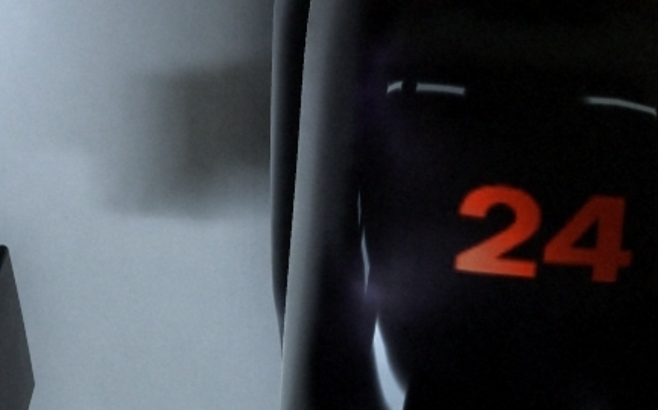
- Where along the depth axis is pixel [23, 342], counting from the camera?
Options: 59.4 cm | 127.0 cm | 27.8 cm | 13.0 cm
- 13.0 cm
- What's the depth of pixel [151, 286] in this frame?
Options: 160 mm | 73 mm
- 160 mm
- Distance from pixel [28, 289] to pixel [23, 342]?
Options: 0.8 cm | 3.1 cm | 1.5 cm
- 3.1 cm
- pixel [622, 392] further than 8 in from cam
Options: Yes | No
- No
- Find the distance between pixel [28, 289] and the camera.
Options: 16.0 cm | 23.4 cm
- 16.0 cm
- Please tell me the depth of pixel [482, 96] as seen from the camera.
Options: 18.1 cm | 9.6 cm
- 9.6 cm
